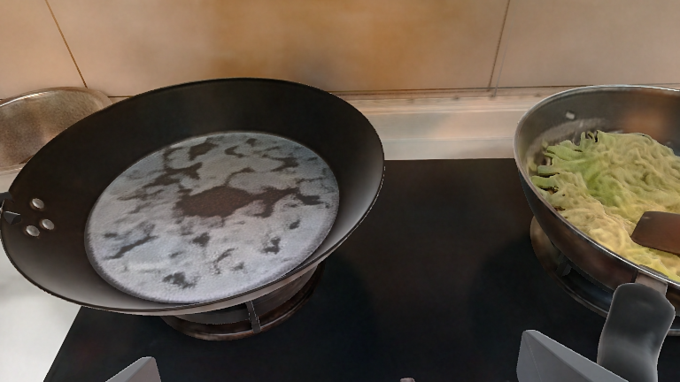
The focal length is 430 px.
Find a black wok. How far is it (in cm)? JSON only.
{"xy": [119, 194], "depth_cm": 45.2}
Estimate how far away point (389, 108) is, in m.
0.670
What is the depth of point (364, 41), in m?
0.604
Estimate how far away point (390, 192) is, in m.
0.581
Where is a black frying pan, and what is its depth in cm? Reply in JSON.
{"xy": [604, 108], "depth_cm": 51.9}
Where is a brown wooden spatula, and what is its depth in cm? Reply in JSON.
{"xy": [663, 227], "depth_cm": 41.3}
